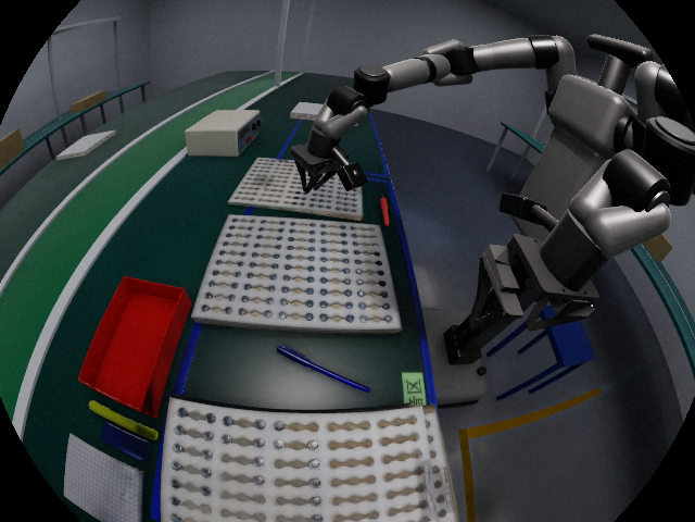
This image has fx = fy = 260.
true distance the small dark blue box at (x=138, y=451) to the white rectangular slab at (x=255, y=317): 26.0cm
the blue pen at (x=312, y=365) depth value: 32.2cm
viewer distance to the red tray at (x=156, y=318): 32.1cm
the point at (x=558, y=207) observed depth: 40.7cm
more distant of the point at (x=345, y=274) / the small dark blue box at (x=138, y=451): the point at (x=345, y=274)
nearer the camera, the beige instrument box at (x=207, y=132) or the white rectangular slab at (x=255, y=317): the white rectangular slab
